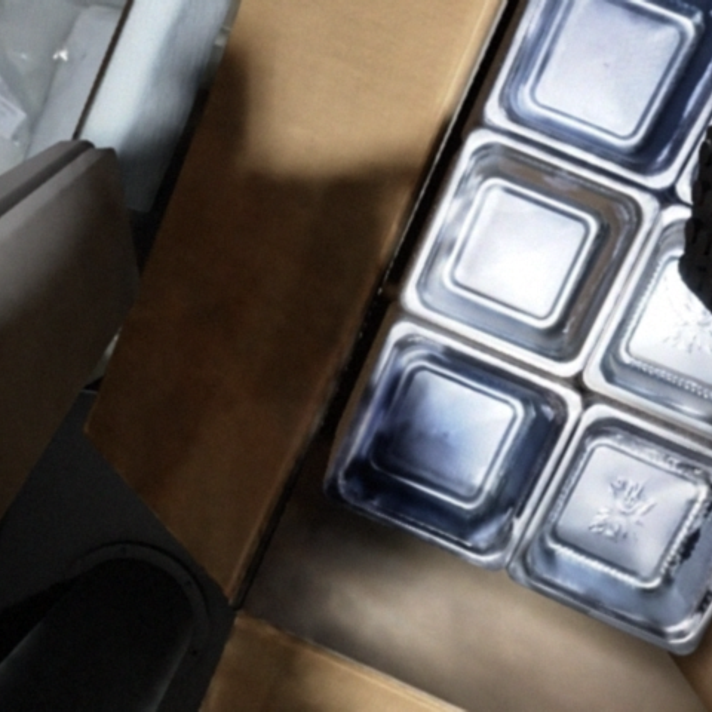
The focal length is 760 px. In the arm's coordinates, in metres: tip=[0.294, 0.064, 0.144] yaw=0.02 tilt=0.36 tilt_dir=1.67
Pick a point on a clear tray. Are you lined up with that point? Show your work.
Clear tray: pixel (528, 279)
Where the gripper would land: (397, 216)
Gap right in the image ≈ 0.072 m
Gap up in the image ≈ -0.031 m
Image right, in the arm's axes = (cos(yaw), sin(yaw)) = (cos(0.02), sin(0.02)) = (1.000, 0.020)
Image up, in the arm's axes = (-sin(yaw), cos(yaw)) = (-0.020, 1.000)
Move = gap right × image right + gap up × image up = 0.072 × (1.000, 0.020) + (-0.031) × (-0.020, 1.000) = (0.073, -0.030) m
Goal = tip + move = (0.294, 0.064) + (0.073, -0.030) = (0.367, 0.034) m
Length of the move = √(0.073² + (-0.030)²) = 0.079 m
Lined up (within 0.02 m)? 0.079 ≥ 0.02, so no
